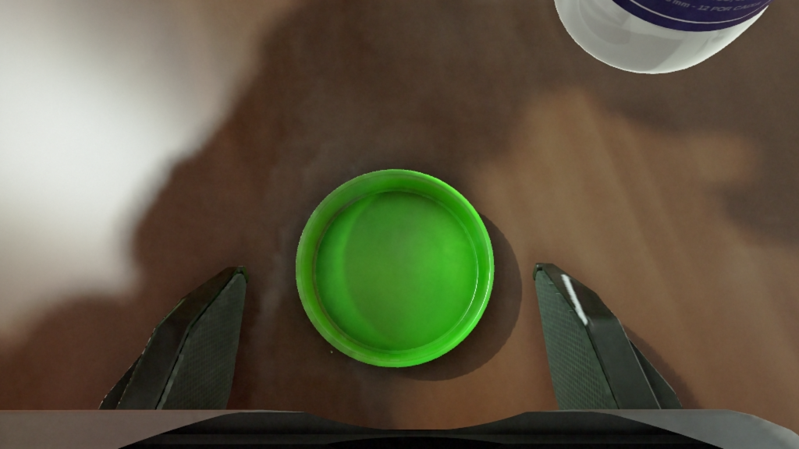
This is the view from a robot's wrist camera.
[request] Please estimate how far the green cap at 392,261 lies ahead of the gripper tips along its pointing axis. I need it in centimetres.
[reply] ~1.2 cm.
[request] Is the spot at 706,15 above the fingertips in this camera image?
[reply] Yes.
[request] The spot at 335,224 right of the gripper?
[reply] No.
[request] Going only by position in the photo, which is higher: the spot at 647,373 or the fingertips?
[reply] The fingertips.
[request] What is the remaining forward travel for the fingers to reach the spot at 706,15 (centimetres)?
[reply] ~4.4 cm.
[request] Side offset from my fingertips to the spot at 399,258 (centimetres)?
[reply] Right 0.2 cm.
